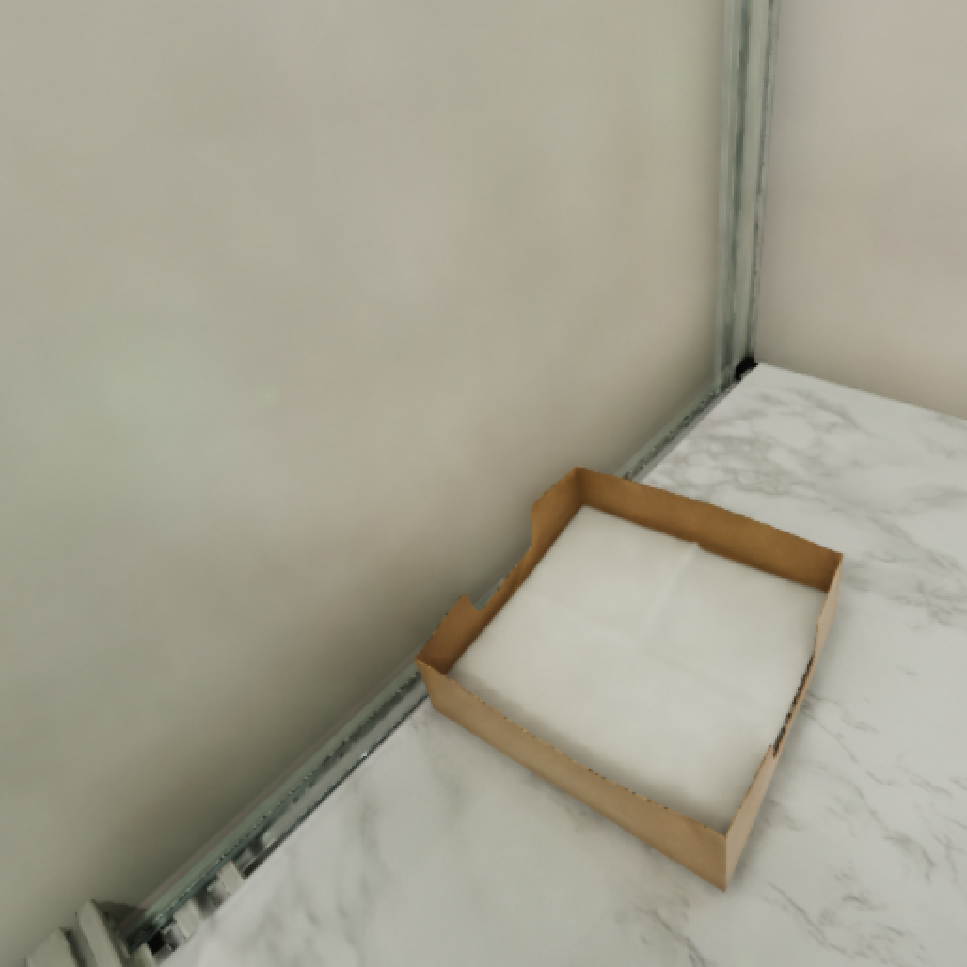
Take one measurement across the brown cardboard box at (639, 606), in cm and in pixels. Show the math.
Physical size ≈ 22.6 cm
Edge pixels: (563, 791), (684, 497)
Apparent size = sqrt((684 - 563)^2 + (791 - 497)^2) = 318 px
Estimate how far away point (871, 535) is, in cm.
54.2
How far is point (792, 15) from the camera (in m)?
0.58
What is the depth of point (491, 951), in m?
0.37
